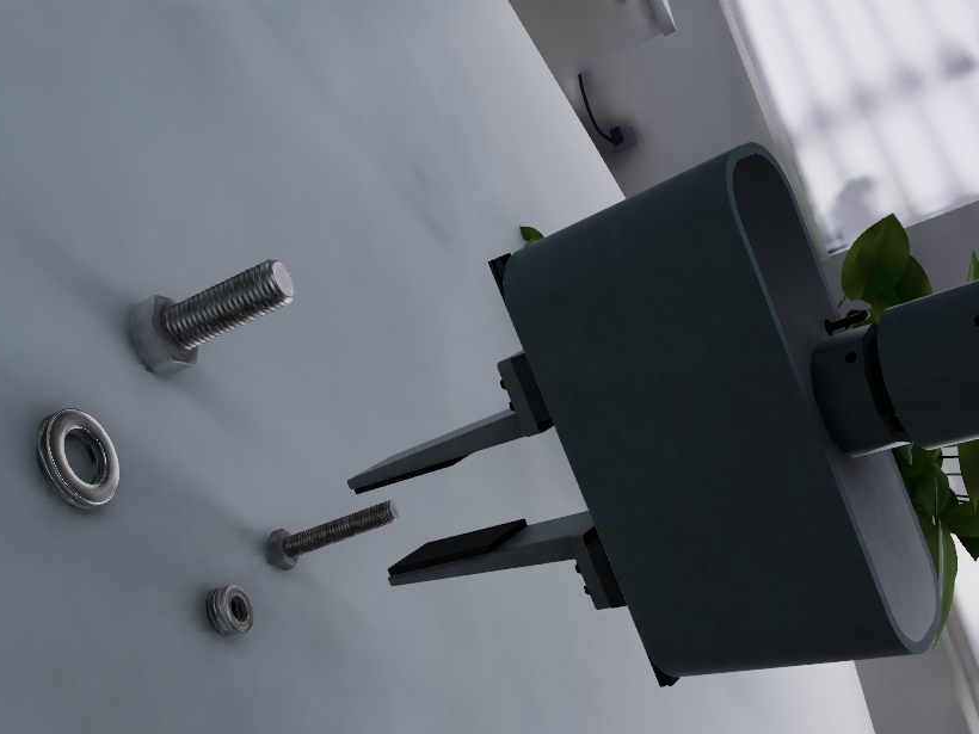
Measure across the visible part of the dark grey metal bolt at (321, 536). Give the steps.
True size ≈ 6.1 cm
Edge pixels: (269, 554), (398, 511)
Size in the image = sqrt((398 - 269)^2 + (554 - 511)^2) = 136 px
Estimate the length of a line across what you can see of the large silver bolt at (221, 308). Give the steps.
True size ≈ 6.9 cm
Edge pixels: (137, 347), (292, 276)
Size in the image = sqrt((292 - 137)^2 + (347 - 276)^2) = 170 px
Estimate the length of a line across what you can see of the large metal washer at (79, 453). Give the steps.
True size ≈ 3.6 cm
Edge pixels: (61, 410), (101, 504)
Size in the image = sqrt((101 - 61)^2 + (504 - 410)^2) = 102 px
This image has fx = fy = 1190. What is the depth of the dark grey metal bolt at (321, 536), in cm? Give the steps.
Depth = focal length * true size / size in the image = 1190 * 6.1 / 136 = 53.4 cm
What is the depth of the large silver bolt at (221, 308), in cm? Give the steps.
Depth = focal length * true size / size in the image = 1190 * 6.9 / 170 = 48.3 cm
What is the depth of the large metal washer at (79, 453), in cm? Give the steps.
Depth = focal length * true size / size in the image = 1190 * 3.6 / 102 = 42.0 cm
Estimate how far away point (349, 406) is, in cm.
64.3
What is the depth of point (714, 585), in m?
0.373
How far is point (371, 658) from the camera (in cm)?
57.1
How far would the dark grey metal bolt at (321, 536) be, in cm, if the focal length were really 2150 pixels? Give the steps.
Depth = focal length * true size / size in the image = 2150 * 6.1 / 136 = 96.4 cm
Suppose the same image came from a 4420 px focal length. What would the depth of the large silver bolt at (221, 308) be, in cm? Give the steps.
Depth = focal length * true size / size in the image = 4420 * 6.9 / 170 = 179.4 cm
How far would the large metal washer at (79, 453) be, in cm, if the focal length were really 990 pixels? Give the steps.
Depth = focal length * true size / size in the image = 990 * 3.6 / 102 = 34.9 cm
